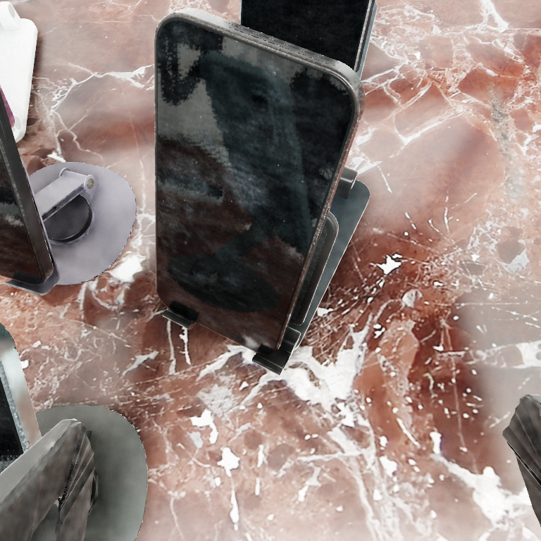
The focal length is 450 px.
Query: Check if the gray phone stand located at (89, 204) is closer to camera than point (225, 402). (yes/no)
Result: No.
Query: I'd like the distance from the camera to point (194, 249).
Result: 20.2 cm.
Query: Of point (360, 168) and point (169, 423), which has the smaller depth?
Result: Point (169, 423).
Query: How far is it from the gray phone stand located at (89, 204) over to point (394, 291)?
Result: 19.4 cm.
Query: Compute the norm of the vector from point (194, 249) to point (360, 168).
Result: 14.2 cm.
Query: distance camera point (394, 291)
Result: 26.4 cm.
